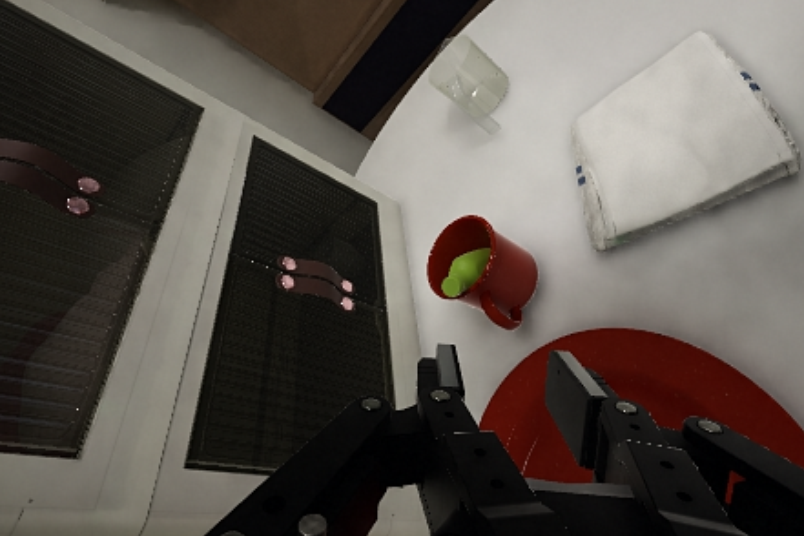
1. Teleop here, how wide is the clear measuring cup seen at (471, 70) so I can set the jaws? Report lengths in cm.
11.7
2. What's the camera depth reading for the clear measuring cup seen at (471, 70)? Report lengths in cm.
56.8
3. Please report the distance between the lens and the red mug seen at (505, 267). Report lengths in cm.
40.9
